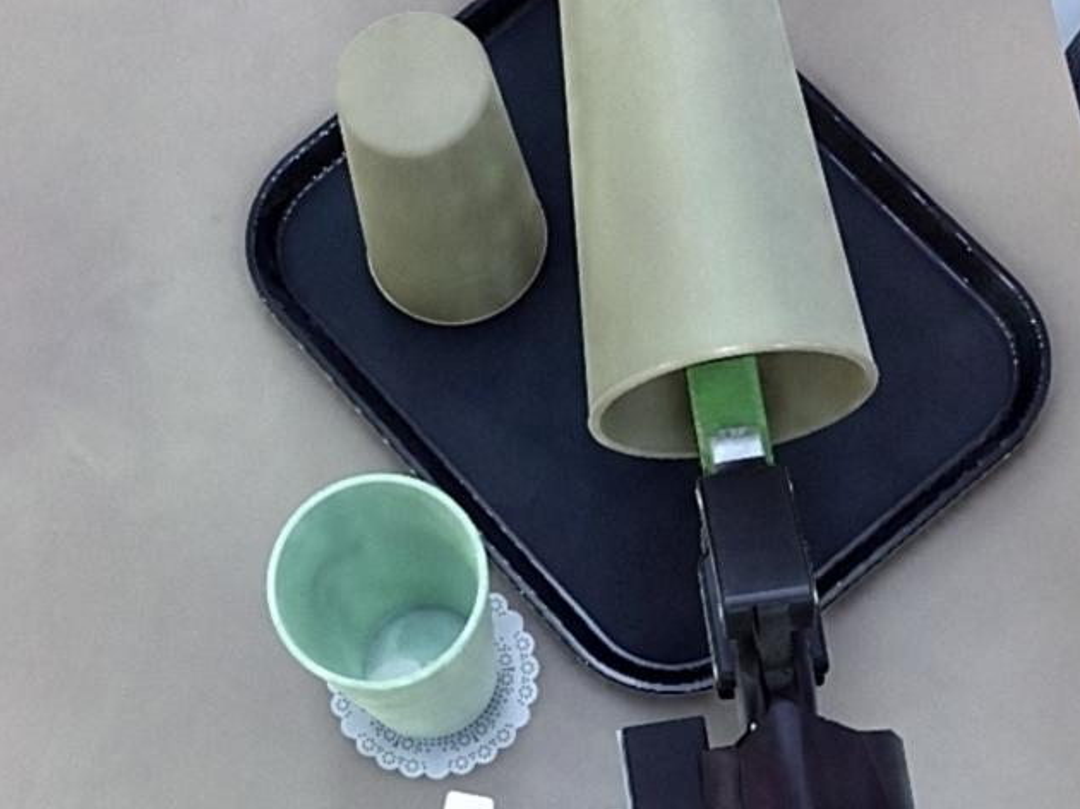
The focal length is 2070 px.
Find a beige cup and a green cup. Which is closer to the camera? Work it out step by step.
Beige cup: pixel (664, 221), depth ≈ 61.4 cm
Green cup: pixel (378, 599), depth ≈ 94.5 cm
Compare the depths: 61.4 < 94.5
Closer: beige cup
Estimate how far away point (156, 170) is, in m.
1.056
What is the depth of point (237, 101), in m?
1.059
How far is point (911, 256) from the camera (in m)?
0.980
